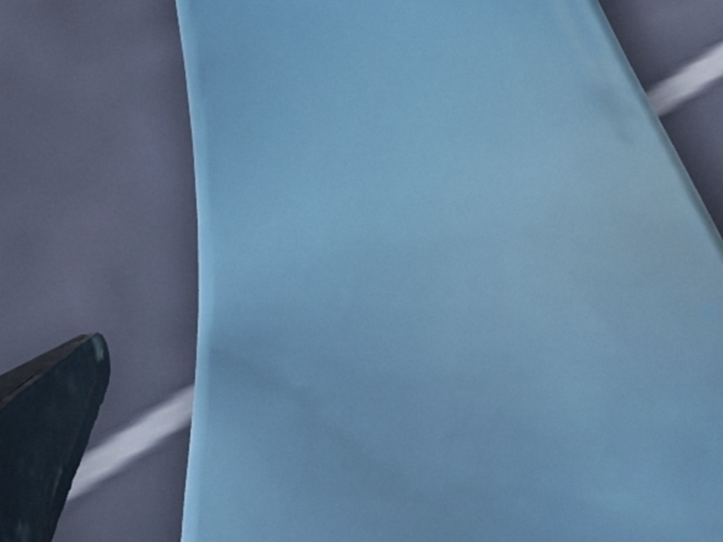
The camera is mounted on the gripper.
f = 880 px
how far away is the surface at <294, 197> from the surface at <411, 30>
3.7 cm.

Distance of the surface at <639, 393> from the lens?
13.0 cm.

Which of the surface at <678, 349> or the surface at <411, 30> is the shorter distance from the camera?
The surface at <678, 349>.

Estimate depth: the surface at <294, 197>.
14.3 cm.

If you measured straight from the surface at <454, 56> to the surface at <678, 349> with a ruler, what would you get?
6.0 cm.

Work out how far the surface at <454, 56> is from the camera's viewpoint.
15.0 cm.

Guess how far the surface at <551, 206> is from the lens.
14.0 cm.

